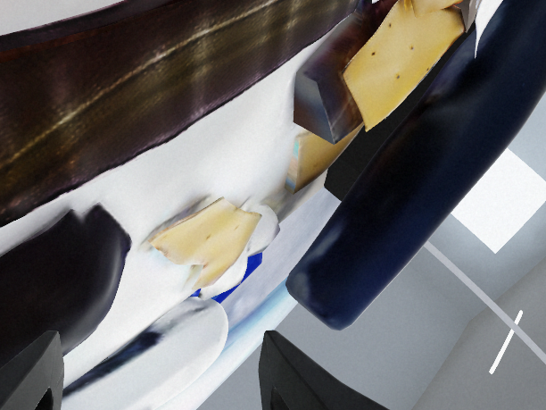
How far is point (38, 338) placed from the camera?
0.093 m

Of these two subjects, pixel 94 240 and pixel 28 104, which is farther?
pixel 94 240

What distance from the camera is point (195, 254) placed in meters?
0.561

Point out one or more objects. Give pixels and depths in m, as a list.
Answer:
- large dark fabric roll (450, 154): 0.589 m

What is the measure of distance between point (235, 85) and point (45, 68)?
0.175 m

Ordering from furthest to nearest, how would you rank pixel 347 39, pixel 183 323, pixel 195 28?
pixel 183 323 → pixel 347 39 → pixel 195 28

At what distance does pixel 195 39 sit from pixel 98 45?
7.7 cm

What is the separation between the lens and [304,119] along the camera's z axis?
0.543 m

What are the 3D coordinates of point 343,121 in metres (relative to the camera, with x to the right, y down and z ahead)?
(0.082, -0.093, 0.518)

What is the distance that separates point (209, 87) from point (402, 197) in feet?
1.159

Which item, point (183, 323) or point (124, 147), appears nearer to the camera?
point (124, 147)

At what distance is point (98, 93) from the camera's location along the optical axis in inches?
9.41

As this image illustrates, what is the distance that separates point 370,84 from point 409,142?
0.455 ft

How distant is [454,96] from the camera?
595 millimetres

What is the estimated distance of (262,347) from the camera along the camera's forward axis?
115 millimetres

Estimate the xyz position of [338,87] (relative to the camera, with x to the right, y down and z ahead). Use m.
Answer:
(0.073, -0.123, 0.487)

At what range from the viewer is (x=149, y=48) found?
0.249 metres

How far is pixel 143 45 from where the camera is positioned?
0.798ft
